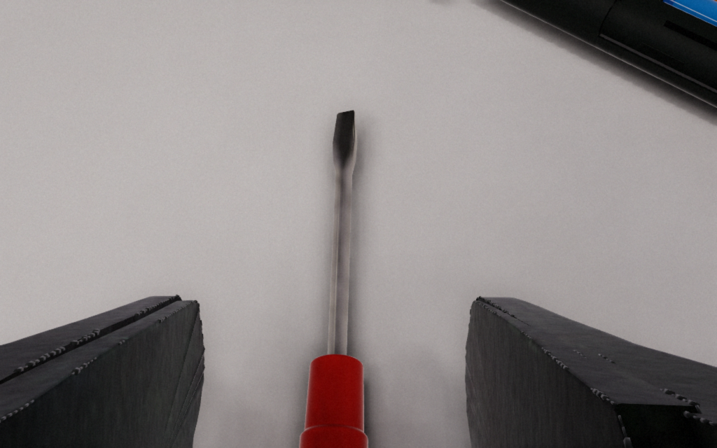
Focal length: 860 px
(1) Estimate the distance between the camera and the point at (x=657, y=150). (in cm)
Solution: 16.3
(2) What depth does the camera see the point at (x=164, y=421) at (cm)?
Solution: 8.8
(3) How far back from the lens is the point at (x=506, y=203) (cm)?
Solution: 15.7
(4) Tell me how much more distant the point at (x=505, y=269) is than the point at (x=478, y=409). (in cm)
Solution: 5.0
